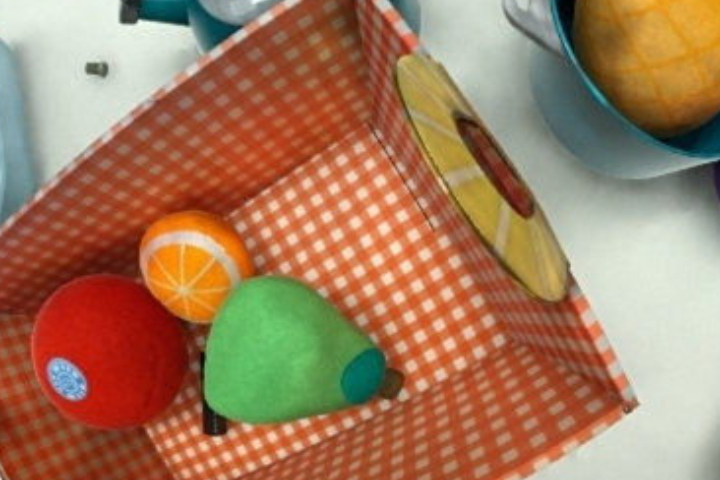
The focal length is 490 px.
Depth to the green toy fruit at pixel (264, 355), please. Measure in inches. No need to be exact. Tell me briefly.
Looks like 7 inches.
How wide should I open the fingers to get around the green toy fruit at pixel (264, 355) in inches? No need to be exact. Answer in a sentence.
I'd estimate 3 inches.
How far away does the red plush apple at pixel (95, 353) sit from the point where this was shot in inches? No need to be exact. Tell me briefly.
Somewhere near 8 inches.
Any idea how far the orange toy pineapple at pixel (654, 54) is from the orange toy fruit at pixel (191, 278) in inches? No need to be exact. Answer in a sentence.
I get 8 inches.
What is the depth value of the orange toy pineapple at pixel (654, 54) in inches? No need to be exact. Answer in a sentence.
It's roughly 6 inches from the lens.
